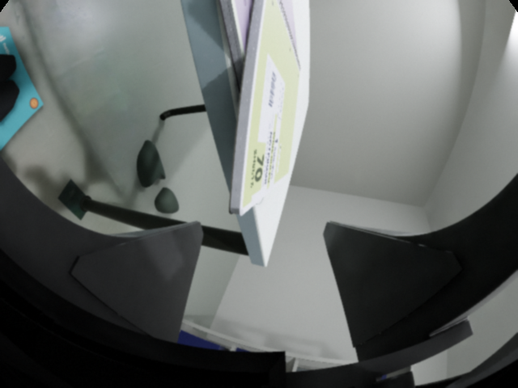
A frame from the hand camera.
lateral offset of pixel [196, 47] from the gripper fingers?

left 50 millimeters

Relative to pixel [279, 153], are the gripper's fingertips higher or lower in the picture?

lower

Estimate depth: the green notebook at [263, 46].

139 millimeters

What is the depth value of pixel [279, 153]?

276 millimeters

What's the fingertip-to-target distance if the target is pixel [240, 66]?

115 millimeters

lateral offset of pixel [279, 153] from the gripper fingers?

right 24 millimeters

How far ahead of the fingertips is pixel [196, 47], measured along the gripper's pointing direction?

91 millimeters

